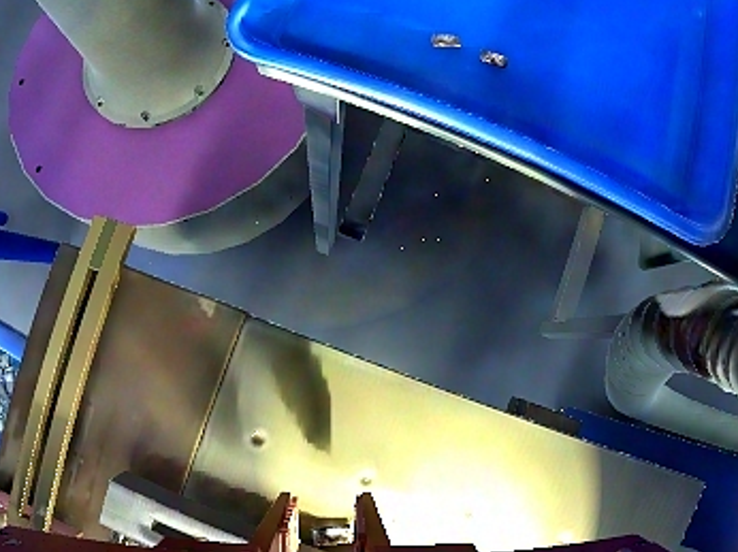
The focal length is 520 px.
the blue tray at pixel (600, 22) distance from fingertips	35.0 cm
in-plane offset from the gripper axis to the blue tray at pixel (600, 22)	right by 18.4 cm / up by 28.7 cm
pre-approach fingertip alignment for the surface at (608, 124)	right by 17.5 cm / up by 20.5 cm
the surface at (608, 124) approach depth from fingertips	8.4 cm
